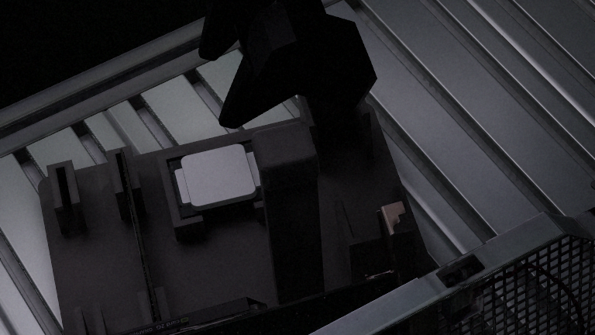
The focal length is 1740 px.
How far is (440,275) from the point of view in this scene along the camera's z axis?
76.5 centimetres

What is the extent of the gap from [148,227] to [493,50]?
9.89 inches

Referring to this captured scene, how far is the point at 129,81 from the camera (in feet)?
3.633

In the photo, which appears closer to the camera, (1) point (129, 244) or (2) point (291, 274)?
(2) point (291, 274)

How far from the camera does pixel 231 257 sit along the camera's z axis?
3.250 feet

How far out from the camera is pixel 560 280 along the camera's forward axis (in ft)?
2.688

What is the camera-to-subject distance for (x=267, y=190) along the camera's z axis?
85.8 cm

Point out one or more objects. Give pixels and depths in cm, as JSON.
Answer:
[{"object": "silver cpu chip", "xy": [235, 170], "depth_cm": 101.6}]

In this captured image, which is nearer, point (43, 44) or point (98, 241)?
point (98, 241)

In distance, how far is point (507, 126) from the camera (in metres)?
1.050

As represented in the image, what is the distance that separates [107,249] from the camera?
1004 mm

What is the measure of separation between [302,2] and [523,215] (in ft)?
0.641

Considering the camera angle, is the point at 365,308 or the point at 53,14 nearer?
the point at 365,308

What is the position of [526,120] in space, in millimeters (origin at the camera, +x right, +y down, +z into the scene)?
(139, -28, 1052)

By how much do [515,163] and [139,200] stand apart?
8.80 inches

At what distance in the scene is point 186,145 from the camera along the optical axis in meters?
1.053

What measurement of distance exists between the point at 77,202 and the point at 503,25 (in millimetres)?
302

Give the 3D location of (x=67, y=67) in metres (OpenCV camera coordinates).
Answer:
(-0.309, -0.134, 2.336)
